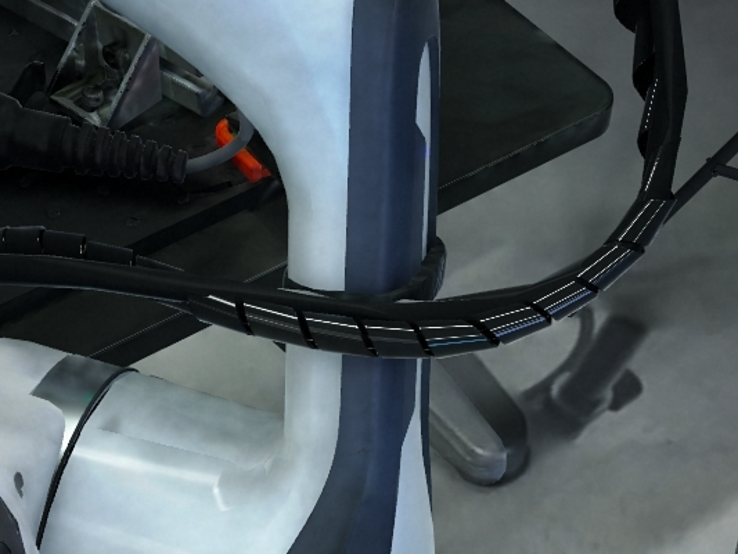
**Question:** What's the depth to pixel (496, 449) in mm? Return JSON.
**Answer:** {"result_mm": 1720}

**Question:** Where along the depth axis is pixel (254, 517), counting from the camera in mm? Return JSON.
**Answer:** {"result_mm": 611}

**Question:** How far is it from pixel (78, 436) over to pixel (496, 449) in mm? Return JSON.
**Answer:** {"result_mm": 1109}

